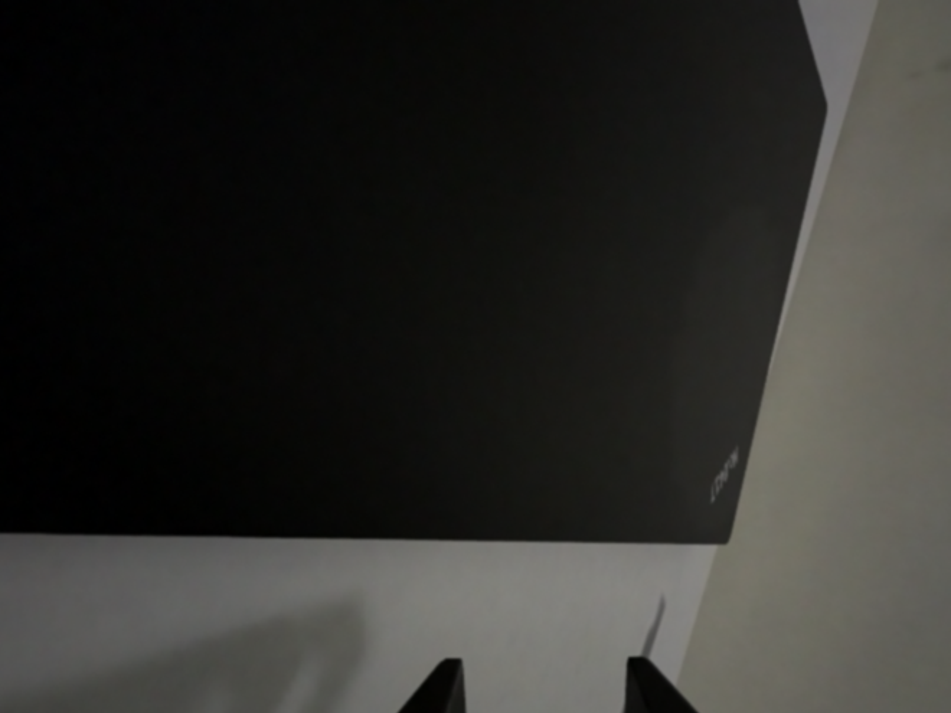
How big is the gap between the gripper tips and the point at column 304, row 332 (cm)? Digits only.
6.5
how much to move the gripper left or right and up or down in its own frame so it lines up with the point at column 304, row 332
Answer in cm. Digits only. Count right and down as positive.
-3.5, -5.2
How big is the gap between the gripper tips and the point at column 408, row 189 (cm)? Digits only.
8.3
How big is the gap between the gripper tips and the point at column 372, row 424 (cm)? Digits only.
5.1
